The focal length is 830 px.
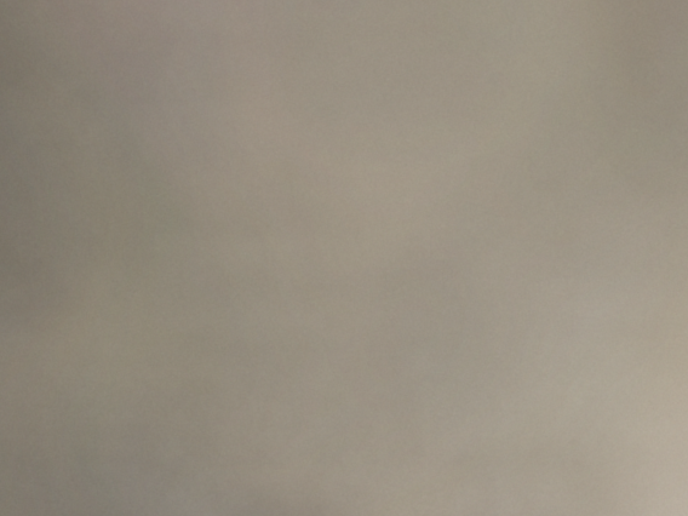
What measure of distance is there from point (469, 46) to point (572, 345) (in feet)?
0.371

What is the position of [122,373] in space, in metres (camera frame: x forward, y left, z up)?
(0.306, 0.080, -0.042)

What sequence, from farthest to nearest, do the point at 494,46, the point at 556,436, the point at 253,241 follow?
the point at 556,436
the point at 253,241
the point at 494,46

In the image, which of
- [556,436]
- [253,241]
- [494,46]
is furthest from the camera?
[556,436]

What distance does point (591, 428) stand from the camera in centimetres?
30.8

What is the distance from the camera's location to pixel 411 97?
10.71 inches

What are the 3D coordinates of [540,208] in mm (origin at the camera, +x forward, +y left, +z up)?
(282, -67, 17)

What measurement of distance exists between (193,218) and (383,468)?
0.118 metres

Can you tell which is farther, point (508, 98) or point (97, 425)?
point (97, 425)

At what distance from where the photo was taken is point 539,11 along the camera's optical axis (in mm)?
262

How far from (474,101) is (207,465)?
16.6cm

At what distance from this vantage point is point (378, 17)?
26.5 cm

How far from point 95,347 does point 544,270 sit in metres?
0.162

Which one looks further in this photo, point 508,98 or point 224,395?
point 224,395

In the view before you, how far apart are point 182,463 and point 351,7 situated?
0.580 ft

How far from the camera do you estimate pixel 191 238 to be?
0.289 m

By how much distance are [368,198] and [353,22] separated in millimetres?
58

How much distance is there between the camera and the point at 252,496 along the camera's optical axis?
321 millimetres

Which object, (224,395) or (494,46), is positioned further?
(224,395)

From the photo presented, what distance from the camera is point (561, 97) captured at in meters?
0.271

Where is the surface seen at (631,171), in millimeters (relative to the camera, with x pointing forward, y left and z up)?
(277, -97, 29)

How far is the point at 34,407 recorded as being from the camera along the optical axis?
1.021 feet

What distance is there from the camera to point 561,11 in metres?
0.262
